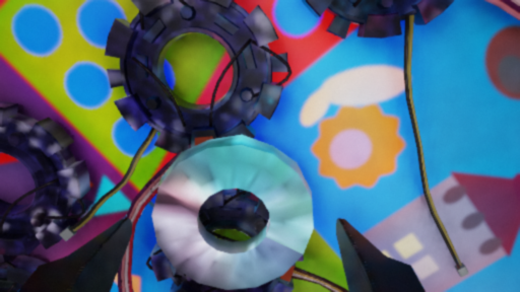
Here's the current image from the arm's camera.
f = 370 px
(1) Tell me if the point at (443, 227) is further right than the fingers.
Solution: yes
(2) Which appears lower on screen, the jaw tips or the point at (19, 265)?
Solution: the point at (19, 265)
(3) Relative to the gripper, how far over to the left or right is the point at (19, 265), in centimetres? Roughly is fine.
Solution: left: 9 centimetres
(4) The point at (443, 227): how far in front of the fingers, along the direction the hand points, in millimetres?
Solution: 13 millimetres
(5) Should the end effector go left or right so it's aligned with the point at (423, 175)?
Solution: right
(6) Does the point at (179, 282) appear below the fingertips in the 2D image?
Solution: yes
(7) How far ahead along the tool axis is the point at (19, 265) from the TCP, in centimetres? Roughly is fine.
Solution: 1 centimetre
